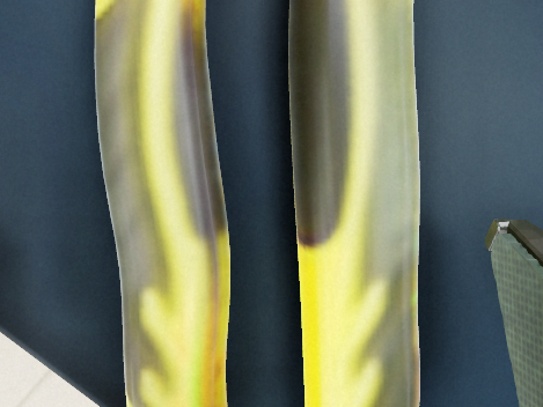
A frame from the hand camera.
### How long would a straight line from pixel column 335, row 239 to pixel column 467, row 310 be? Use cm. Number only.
4.0

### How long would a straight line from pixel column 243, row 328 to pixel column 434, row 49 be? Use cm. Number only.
6.3

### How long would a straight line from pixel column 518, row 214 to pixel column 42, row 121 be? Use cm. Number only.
9.0

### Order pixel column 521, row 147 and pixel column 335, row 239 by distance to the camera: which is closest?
pixel column 335, row 239

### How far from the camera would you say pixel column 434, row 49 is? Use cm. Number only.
11.8

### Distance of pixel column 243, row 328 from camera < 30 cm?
yes

